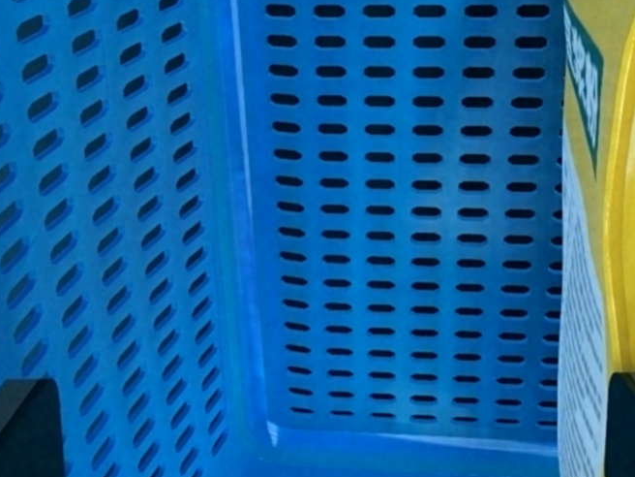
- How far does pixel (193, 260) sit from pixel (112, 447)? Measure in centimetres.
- 6.6 centimetres
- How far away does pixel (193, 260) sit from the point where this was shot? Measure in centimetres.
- 26.4 centimetres
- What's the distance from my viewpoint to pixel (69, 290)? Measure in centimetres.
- 18.9 centimetres
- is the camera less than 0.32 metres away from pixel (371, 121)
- yes
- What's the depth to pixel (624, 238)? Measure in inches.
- 5.4 inches
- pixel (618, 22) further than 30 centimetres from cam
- no
